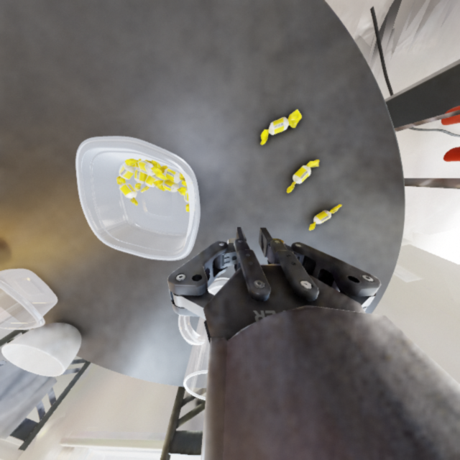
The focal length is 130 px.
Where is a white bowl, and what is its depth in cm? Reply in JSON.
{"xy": [54, 356], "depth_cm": 35.2}
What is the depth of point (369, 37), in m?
0.64
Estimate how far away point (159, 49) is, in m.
0.17
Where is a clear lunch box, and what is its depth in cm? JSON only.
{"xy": [170, 227], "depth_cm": 26.5}
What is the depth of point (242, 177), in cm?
22.1
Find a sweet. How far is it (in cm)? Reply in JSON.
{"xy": [284, 123], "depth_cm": 17.9}
